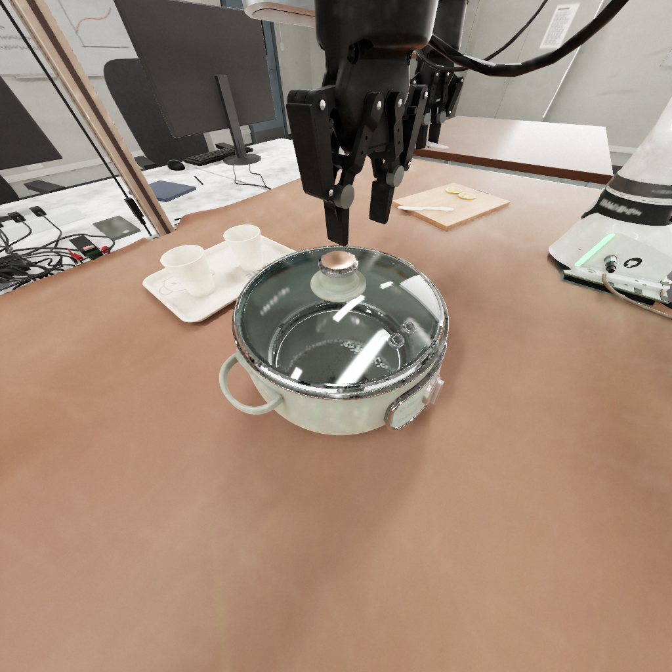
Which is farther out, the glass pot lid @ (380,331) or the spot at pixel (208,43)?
the spot at pixel (208,43)
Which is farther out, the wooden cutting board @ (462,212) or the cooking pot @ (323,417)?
the wooden cutting board
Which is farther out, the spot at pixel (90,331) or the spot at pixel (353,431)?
the spot at pixel (90,331)
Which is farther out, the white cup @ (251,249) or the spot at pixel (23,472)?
the white cup @ (251,249)
